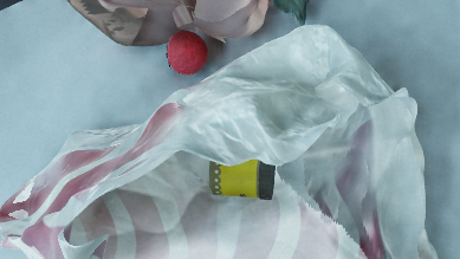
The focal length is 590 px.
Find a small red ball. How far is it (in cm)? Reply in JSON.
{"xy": [186, 51], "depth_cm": 58.7}
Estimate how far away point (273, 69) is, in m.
0.430
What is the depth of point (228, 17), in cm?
60.1
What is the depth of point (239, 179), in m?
0.495
